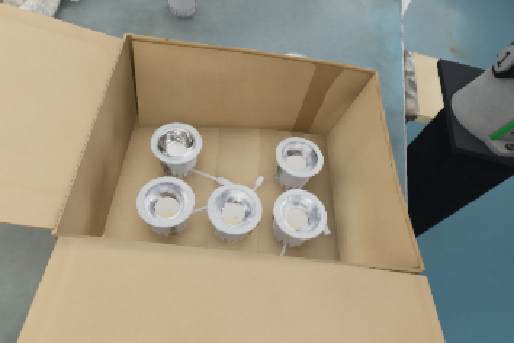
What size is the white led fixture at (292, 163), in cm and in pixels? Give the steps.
Actual size: about 7.1 cm
Endpoints: (277, 180), (313, 143)
Apparent size = sqrt((313 - 277)^2 + (180 - 143)^2) = 52 px
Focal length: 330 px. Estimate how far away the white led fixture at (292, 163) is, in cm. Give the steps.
Depth = focal length * actual size / apparent size = 330 * 7.1 / 52 = 45.1 cm
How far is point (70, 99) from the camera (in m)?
0.324
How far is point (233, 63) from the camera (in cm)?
42.8
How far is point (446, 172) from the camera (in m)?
0.691
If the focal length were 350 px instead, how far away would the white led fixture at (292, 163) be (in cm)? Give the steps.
Depth = focal length * actual size / apparent size = 350 * 7.1 / 52 = 47.8 cm
